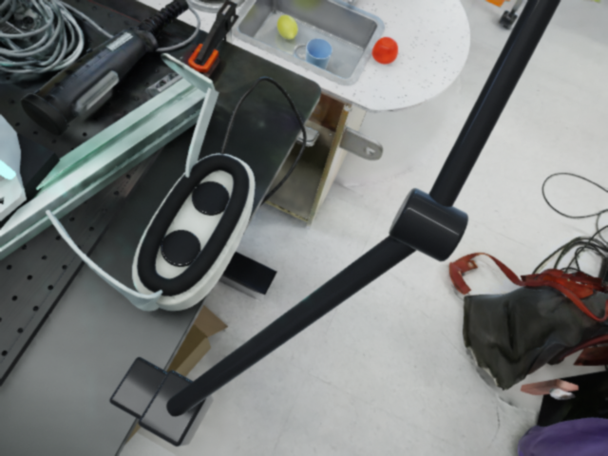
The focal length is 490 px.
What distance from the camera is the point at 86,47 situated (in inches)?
25.19

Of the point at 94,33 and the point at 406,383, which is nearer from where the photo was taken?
the point at 94,33

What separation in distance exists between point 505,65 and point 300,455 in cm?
106.5

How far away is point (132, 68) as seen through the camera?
63.6cm

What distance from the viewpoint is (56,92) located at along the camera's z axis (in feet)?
1.799

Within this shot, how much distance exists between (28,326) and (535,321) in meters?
0.941

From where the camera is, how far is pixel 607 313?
910mm

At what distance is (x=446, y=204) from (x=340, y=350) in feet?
3.257

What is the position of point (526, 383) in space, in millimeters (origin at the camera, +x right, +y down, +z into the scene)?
(581, 405, 1267)

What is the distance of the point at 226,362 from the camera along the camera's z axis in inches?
16.05

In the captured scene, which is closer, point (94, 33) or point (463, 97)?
point (94, 33)

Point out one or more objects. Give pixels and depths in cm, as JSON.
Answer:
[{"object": "headset", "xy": [209, 218], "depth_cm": 51.1}, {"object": "yellow lemon", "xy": [286, 31], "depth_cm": 94.0}, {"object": "red tomato", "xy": [386, 47], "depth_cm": 85.6}, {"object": "fabric bag", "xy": [530, 332], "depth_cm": 103.1}, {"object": "grey cable", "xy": [47, 46], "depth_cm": 59.5}]

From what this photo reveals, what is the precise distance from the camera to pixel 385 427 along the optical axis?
1183 mm

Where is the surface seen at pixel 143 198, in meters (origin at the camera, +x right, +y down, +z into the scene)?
(-0.191, -0.036, 0.581)

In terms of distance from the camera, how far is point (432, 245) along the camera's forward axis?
0.303 meters

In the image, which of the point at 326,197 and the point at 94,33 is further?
the point at 326,197

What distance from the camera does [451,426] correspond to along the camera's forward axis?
1203 mm

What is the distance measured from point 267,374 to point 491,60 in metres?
1.303
